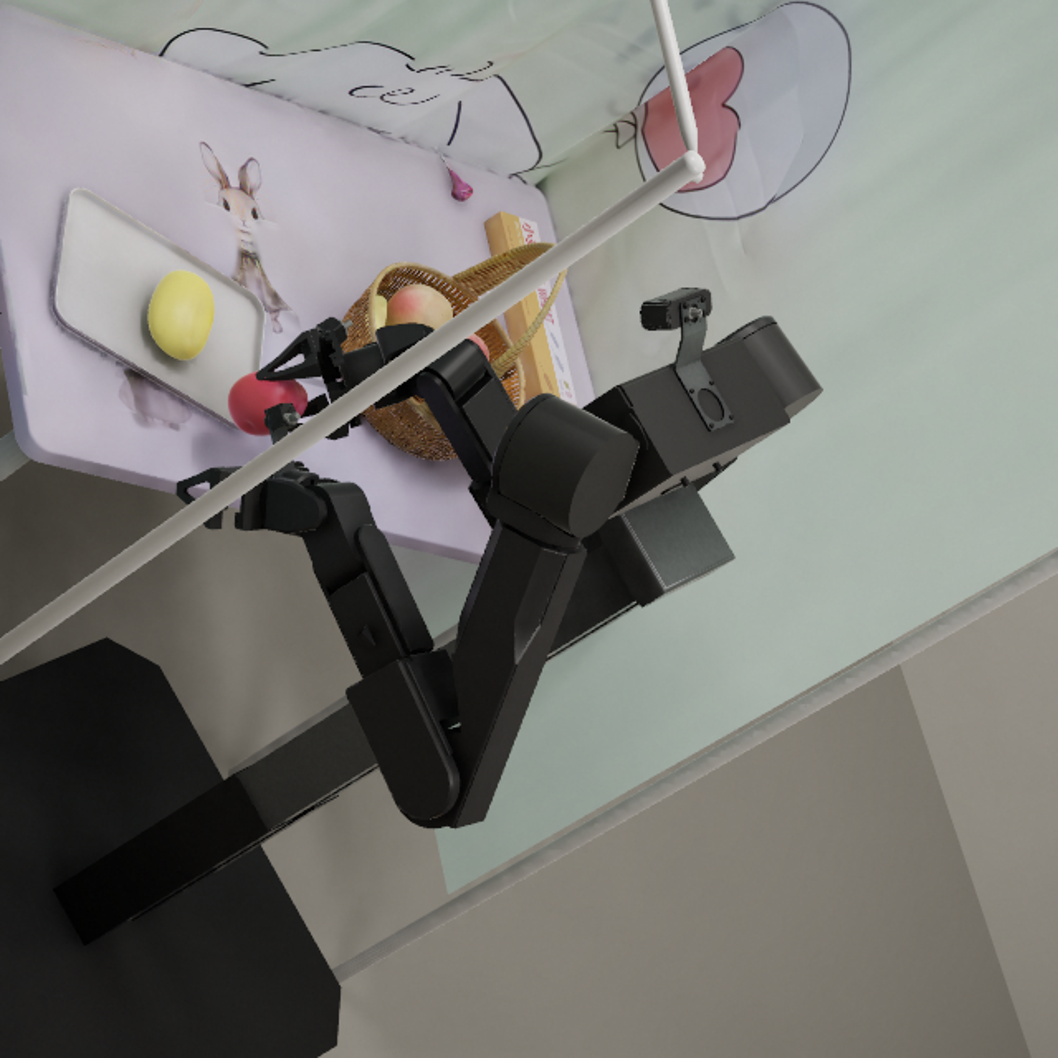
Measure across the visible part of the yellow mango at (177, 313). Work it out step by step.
Physical span ~ 7.6 cm
Opposite edges: (149, 304), (211, 324)
Apparent span = sqrt((211 - 149)**2 + (324 - 304)**2) = 65 px
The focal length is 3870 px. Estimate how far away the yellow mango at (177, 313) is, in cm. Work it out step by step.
Distance = focal length * physical span / apparent span = 3870 * 7.6 / 65 = 452.5 cm
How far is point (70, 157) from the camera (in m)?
4.601
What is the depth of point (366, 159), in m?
5.020
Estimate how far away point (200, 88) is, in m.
4.842
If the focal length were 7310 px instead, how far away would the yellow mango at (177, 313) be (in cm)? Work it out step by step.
Distance = focal length * physical span / apparent span = 7310 * 7.6 / 65 = 854.7 cm
